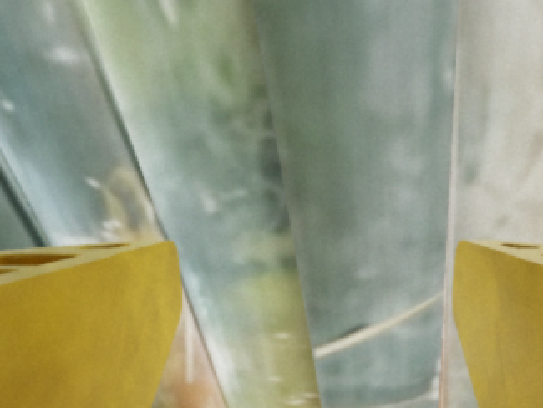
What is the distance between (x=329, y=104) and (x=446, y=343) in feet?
0.379

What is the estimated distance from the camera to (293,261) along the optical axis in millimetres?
162

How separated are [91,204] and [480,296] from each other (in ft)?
0.412

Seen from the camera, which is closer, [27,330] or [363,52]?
[27,330]

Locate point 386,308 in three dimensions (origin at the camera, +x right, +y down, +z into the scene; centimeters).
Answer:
(3.8, 3.4, 15.8)

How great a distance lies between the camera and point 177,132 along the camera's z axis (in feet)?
0.450

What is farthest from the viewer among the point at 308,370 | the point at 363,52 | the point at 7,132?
the point at 308,370

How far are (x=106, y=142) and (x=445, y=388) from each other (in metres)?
0.162

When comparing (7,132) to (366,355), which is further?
(366,355)

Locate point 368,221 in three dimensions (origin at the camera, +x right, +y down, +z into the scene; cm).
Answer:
(2.8, 0.5, 13.7)

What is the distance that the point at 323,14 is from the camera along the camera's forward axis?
103 mm

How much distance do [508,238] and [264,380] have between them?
0.111 meters

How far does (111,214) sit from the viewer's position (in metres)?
0.161

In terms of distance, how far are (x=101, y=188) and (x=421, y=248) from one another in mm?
99

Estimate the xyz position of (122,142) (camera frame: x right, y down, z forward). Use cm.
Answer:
(-4.2, -1.8, 14.6)

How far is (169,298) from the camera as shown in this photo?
0.281 ft

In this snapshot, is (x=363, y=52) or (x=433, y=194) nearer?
(x=363, y=52)

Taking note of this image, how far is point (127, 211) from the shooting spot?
160 mm

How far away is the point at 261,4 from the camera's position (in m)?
0.106

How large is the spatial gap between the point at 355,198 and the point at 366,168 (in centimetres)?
1.0

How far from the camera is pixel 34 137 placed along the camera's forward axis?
0.149 m

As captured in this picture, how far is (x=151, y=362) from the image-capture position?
79 millimetres

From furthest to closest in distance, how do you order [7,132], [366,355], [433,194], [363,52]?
[366,355]
[7,132]
[433,194]
[363,52]
